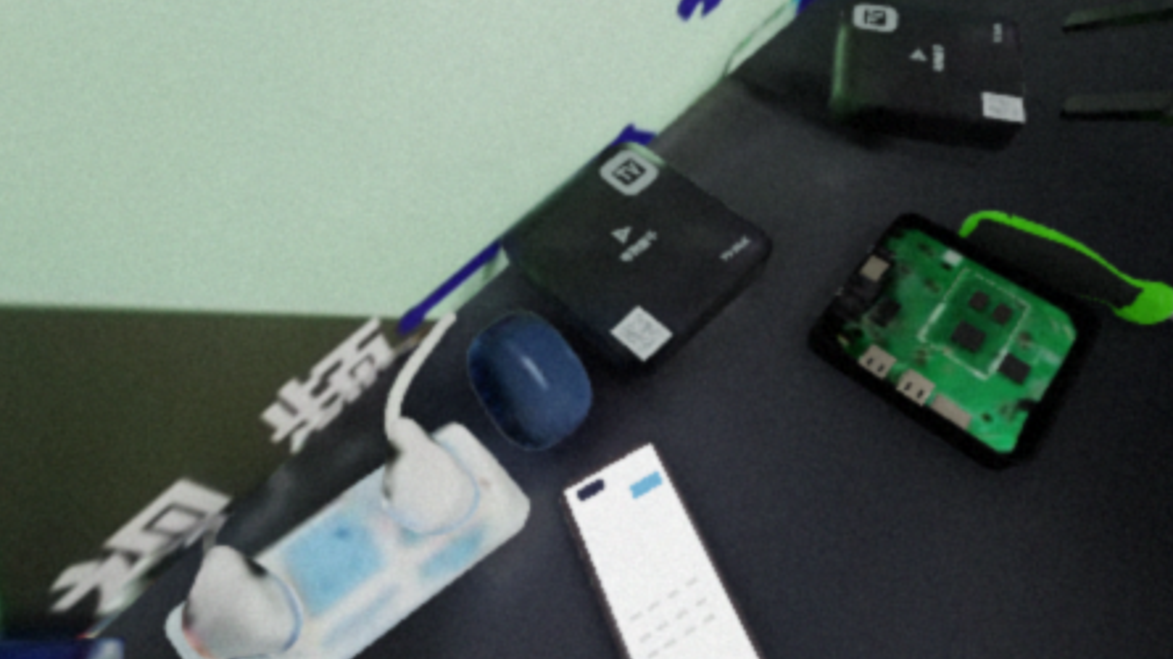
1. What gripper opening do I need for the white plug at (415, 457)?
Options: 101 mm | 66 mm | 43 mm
43 mm
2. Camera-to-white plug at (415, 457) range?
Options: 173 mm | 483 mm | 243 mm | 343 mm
243 mm
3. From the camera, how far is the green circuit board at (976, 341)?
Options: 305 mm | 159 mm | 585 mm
305 mm
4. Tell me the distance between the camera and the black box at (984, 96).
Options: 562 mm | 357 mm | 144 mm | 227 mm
357 mm
